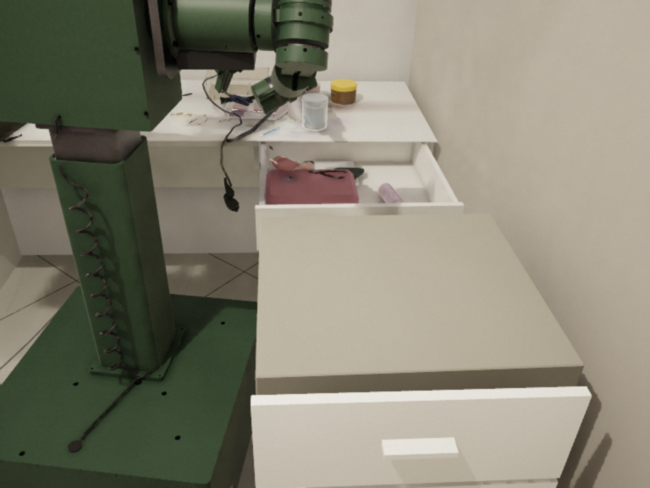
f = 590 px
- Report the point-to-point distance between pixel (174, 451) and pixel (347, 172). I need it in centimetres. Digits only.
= 79
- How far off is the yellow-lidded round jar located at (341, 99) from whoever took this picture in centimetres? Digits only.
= 182
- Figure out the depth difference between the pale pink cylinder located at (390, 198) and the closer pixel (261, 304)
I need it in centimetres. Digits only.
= 57
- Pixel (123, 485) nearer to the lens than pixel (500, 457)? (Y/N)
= N
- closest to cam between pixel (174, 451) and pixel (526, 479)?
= pixel (526, 479)
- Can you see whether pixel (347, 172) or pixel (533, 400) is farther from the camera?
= pixel (347, 172)
